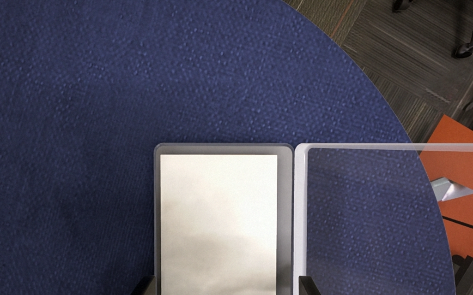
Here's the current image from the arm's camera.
<question>Say how far the tool tip is from pixel <277, 27>.</question>
<answer>around 180 mm</answer>
<question>Lateral shift needed to align the end effector with pixel <131, 270>?</question>
<answer>left by 76 mm</answer>
<question>How far would my fingertips travel in a straight line to get to pixel <288, 40>?</question>
<answer>around 172 mm</answer>
<question>If the hand keeps moving straight where it points, how far until the fingertips are level with pixel <131, 270>?</question>
<answer>around 17 mm</answer>
